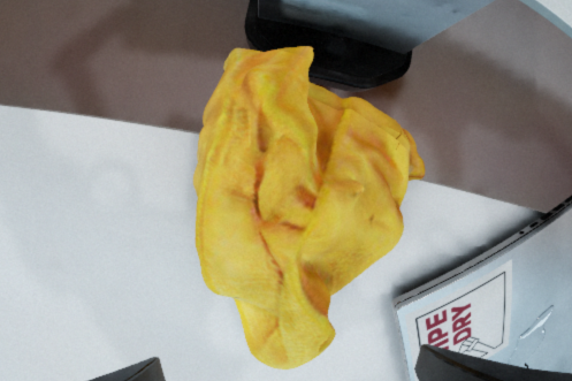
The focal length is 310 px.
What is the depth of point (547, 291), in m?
0.175
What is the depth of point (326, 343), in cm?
13.3
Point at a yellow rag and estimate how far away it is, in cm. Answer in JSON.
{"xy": [284, 190], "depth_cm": 12.5}
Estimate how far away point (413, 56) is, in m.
0.872
